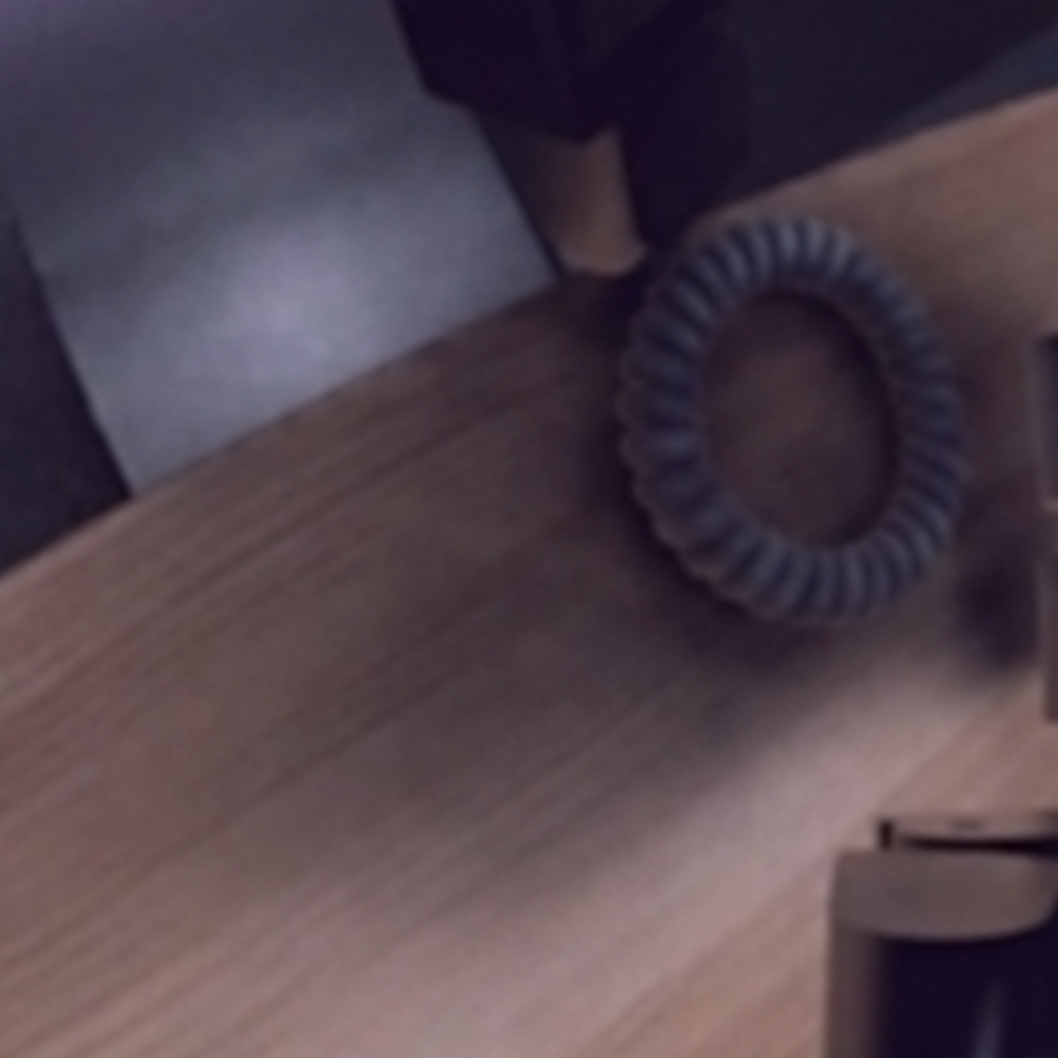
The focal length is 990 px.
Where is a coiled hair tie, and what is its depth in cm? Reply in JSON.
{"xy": [734, 251], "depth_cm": 11.5}
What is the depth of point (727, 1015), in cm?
11.8
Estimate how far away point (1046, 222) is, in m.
0.16
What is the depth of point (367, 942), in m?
0.10
